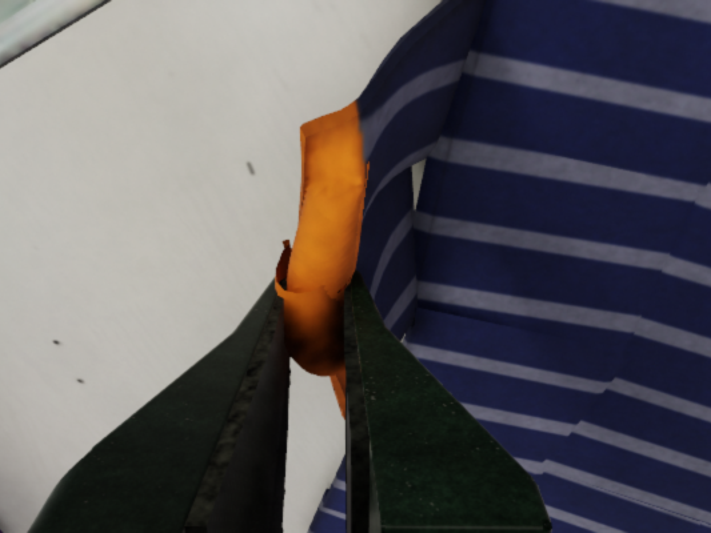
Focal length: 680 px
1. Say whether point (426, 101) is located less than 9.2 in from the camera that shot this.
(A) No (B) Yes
(B)
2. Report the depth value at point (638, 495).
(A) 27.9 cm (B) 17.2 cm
(A)
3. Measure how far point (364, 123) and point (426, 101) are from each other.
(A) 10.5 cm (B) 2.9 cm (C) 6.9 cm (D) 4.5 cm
(D)
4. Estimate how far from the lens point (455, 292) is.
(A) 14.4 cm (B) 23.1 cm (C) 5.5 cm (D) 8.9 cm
(B)
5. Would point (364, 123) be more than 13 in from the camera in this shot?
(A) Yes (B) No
(B)
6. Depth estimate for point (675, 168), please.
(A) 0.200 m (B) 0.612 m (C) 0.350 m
(A)
